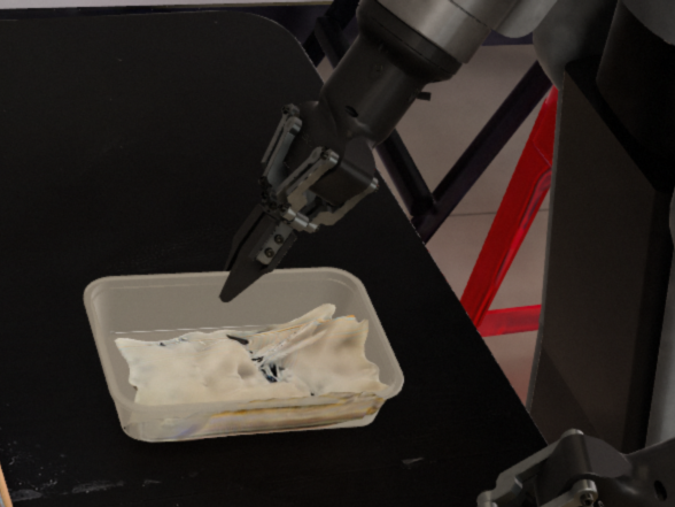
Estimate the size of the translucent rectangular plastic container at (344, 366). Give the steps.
Real span ≈ 17.5 cm
Edge pixels: (101, 361), (390, 345)
Span in pixels = √((390 - 101)² + (361 - 345)²) = 289 px
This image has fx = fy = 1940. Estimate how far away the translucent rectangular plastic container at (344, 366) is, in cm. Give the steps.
Depth = focal length · real span / span in pixels = 1940 · 17.5 / 289 = 117.5 cm
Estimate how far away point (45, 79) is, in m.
1.384
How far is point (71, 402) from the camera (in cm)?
114.1
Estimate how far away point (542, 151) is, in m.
2.094
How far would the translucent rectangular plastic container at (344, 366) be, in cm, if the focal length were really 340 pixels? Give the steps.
Depth = focal length · real span / span in pixels = 340 · 17.5 / 289 = 20.6 cm
